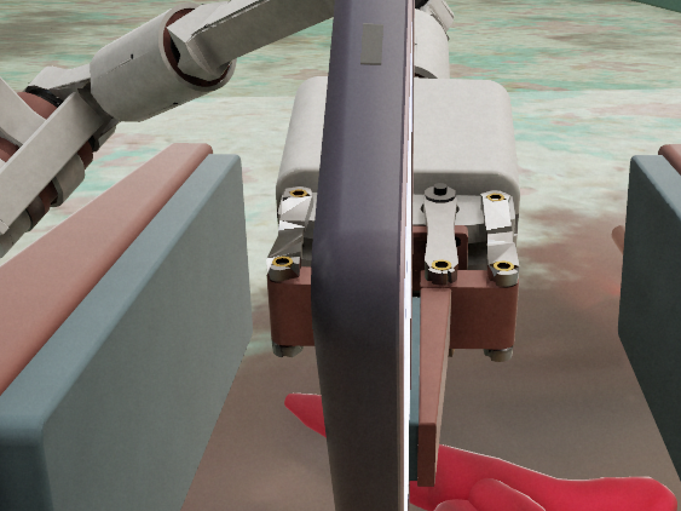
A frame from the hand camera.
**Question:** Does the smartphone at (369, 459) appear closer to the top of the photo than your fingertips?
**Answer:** no

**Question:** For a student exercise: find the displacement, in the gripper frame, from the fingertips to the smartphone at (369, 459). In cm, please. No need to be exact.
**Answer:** left: 1 centimetre, down: 4 centimetres and forward: 2 centimetres

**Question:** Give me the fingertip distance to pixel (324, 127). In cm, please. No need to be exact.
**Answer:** approximately 3 centimetres

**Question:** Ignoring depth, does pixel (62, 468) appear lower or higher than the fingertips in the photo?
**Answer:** lower

